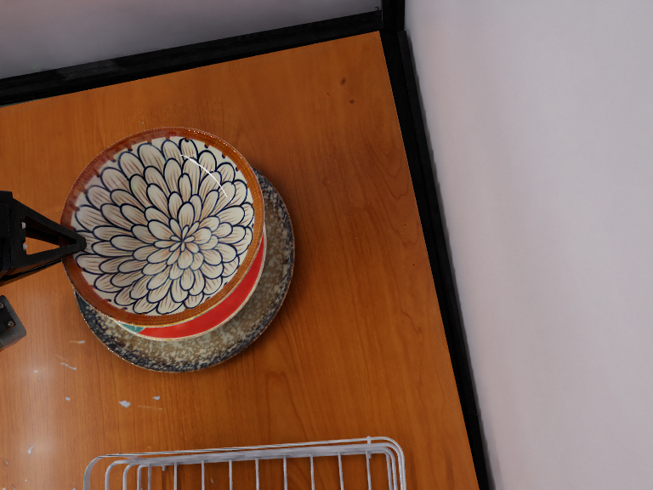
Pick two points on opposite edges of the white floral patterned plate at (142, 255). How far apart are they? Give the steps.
Real size ~ 20.4 cm
Edge pixels: (161, 127), (161, 327)
Size in pixels = 327 - 127 = 200 px
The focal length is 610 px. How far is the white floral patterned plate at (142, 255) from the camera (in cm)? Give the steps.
Distance from the camera = focal length * real size / size in pixels = 610 * 20.4 / 200 = 62.2 cm
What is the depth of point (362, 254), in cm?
73.5
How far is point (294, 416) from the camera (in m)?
0.69
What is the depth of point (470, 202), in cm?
55.2
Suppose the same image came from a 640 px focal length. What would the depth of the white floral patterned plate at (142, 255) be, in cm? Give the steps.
Distance from the camera = focal length * real size / size in pixels = 640 * 20.4 / 200 = 65.3 cm
